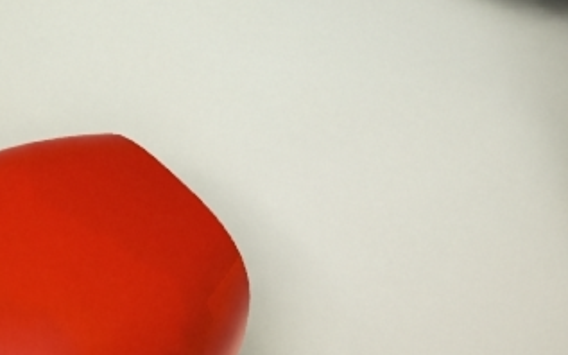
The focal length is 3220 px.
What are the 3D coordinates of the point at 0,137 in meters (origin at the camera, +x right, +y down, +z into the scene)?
(-0.043, -0.006, 0.483)

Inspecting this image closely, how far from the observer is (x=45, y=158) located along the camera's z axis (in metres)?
0.43

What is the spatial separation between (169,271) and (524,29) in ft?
0.35

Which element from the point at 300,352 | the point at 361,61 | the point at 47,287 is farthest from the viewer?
the point at 361,61

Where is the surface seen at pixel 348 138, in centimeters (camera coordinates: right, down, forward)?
(1.0, -0.6, 48.9)

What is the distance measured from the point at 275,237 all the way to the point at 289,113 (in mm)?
24

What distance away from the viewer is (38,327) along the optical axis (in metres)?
0.41

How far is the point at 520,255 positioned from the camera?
0.48m

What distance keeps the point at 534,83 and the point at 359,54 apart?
0.03 m

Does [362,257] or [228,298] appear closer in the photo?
[228,298]

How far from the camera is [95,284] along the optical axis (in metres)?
0.42

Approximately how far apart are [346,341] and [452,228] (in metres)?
0.03

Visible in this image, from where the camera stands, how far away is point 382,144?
1.604 feet

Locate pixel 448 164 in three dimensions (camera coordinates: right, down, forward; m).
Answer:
(0.025, -0.002, 0.488)

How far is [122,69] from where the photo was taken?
0.49 metres

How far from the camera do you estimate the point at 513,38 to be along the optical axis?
0.50 meters

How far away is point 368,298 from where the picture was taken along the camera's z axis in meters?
0.47

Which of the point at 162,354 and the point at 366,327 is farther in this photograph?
the point at 366,327

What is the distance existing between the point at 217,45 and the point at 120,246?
84 mm

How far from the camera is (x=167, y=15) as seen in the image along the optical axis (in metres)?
0.50

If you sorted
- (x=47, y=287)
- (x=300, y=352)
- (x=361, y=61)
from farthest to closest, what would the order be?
(x=361, y=61) → (x=300, y=352) → (x=47, y=287)
